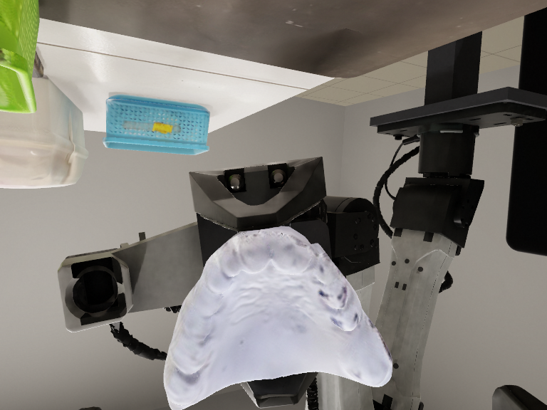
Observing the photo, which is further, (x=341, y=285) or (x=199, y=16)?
(x=199, y=16)

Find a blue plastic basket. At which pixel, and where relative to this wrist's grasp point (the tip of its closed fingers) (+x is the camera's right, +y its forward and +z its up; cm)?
(159, 132), offset (-15.7, 41.9, 14.8)

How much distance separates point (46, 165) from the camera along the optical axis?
16.63 inches

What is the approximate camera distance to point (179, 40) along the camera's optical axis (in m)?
0.290

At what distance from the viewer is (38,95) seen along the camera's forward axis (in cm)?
40.7

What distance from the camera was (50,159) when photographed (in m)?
0.426

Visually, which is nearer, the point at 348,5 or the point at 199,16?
the point at 348,5

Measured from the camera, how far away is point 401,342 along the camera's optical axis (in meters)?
0.417

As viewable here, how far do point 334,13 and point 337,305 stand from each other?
19.0 centimetres

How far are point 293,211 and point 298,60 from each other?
0.716ft

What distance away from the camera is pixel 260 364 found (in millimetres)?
133

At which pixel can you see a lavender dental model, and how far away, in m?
[297, 320], 0.130 m

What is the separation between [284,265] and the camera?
112 mm

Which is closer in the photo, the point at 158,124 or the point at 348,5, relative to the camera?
the point at 348,5

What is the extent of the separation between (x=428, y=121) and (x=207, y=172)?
35.9 cm

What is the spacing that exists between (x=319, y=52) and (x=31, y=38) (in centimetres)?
19.3

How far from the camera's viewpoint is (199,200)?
7.05 inches

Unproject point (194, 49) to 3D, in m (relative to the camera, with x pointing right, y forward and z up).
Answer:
(-0.064, 0.308, 0.125)

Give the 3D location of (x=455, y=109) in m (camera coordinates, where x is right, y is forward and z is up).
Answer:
(0.200, 0.421, 0.105)
